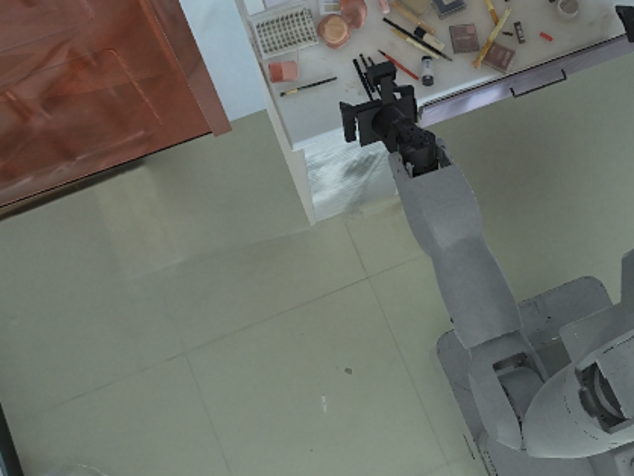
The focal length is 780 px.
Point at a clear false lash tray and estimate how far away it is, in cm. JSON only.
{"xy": [282, 25], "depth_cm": 174.2}
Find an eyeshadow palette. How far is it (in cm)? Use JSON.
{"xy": [501, 58], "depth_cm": 172.8}
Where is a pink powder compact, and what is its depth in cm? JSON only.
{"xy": [355, 15], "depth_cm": 171.8}
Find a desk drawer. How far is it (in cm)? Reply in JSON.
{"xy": [501, 91], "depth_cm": 180.1}
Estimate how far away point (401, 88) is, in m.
1.356
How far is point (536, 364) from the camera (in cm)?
117.3
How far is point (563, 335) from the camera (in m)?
1.542
